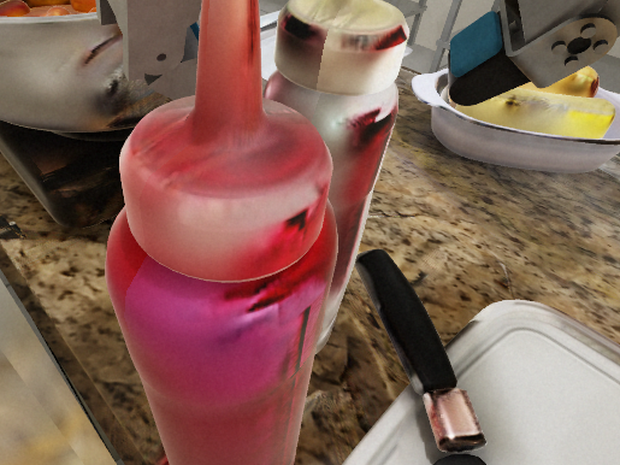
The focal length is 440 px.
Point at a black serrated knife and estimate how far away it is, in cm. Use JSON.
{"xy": [462, 429], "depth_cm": 18.9}
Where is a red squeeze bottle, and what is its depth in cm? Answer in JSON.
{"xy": [194, 366], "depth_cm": 10.2}
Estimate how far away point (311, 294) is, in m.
0.102
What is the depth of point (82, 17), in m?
0.248
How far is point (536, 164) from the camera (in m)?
0.434
